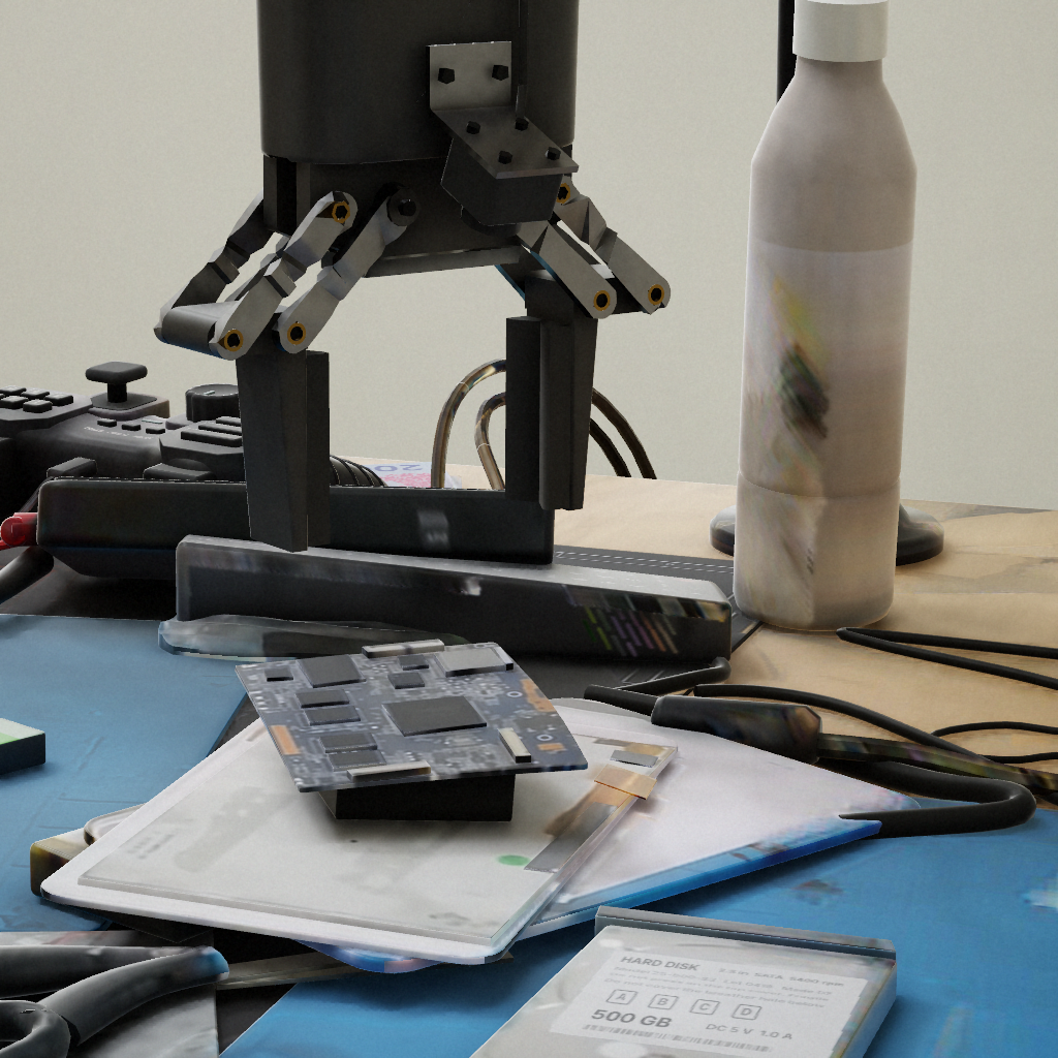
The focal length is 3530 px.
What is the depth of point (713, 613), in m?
1.09
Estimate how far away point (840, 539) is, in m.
1.14
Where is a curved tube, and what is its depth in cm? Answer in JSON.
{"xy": [491, 367], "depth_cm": 135.2}
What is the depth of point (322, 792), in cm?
88.4
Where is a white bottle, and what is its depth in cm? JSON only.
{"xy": [783, 572], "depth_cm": 114.2}
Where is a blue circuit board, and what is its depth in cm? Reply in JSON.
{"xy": [495, 727], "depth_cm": 88.4}
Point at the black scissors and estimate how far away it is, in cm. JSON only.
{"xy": [115, 981], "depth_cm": 78.1}
